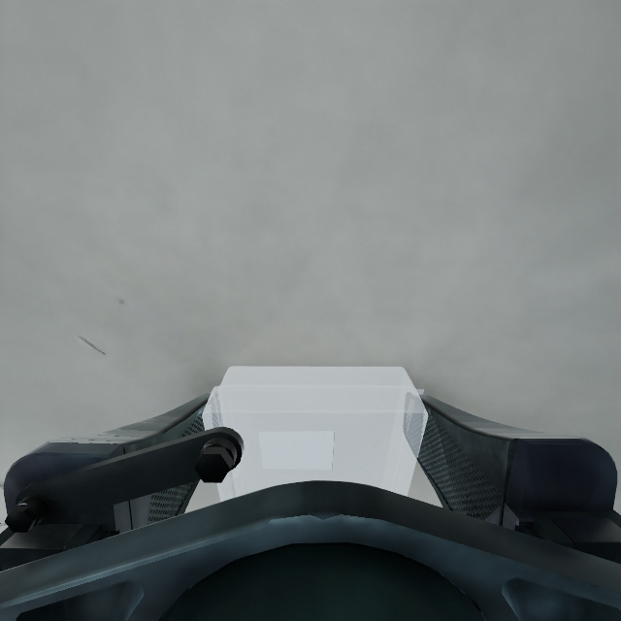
The estimated depth of the point at (261, 158) from the camera is 3.7 in.
The camera's distance to the point at (200, 359) is greater than its distance to the point at (314, 116) by 1.8 in.
The estimated depth of the point at (619, 167) from the camera is 3.7 in.
Measured point to point, the point at (552, 82) and the point at (507, 197) are 1.3 in apart.
The image puts the point at (507, 197) at a depth of 3.9 in.
In the real scene, the point at (113, 138) and the point at (314, 116) are separated by 2.7 in, point to point.
The camera is separated from the point at (552, 82) by 3.3 in.
The estimated depth of the point at (113, 138) from the camera is 3.6 in.
